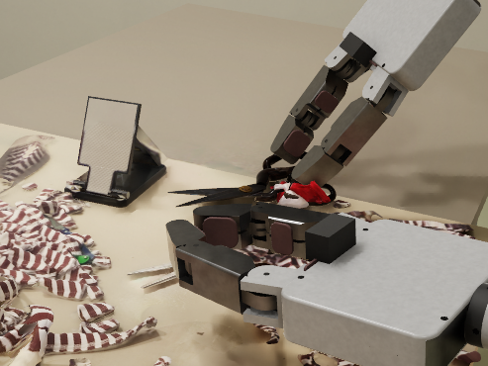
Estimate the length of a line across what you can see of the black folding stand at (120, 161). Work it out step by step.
Physical size ~ 12.1 cm
Opposite edges: (109, 205), (135, 103)
Size in pixels = sqrt((135 - 109)**2 + (205 - 103)**2) = 105 px
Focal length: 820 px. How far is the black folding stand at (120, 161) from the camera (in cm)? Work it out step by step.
Depth = focal length * physical size / size in pixels = 820 * 12.1 / 105 = 94.5 cm
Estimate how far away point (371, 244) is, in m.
0.66
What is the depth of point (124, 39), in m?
1.53
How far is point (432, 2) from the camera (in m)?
0.92
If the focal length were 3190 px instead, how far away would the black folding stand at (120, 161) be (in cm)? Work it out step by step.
Depth = focal length * physical size / size in pixels = 3190 * 12.1 / 105 = 367.6 cm
